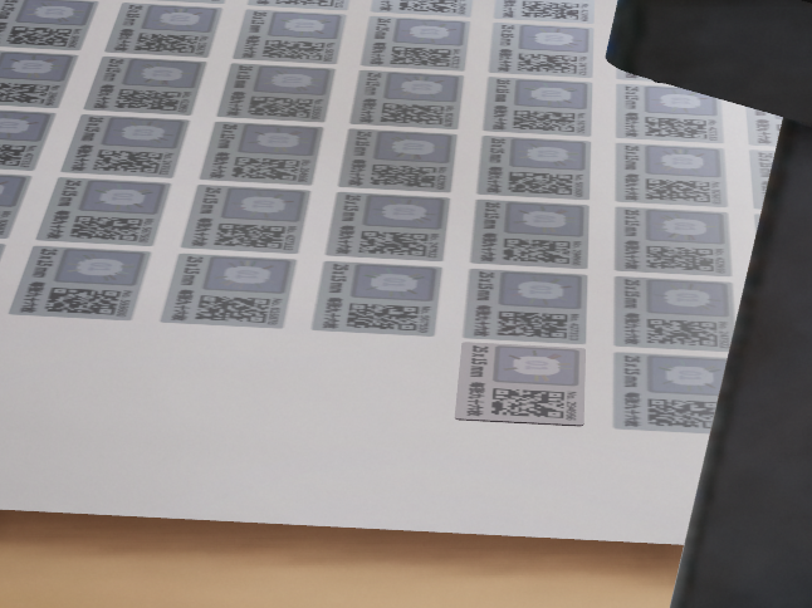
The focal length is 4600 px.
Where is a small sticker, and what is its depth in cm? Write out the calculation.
Position in the image: (505, 368)
Endpoints: (457, 380), (584, 387)
Span in the image = sqrt((584 - 457)^2 + (387 - 380)^2) = 127 px
Physical span ≈ 1.5 cm
Depth = focal length * physical span / span in the image = 4600 * 1.5 / 127 = 54.3 cm
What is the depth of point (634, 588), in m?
0.494
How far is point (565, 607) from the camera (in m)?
0.488
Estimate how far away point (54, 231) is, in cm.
57.8
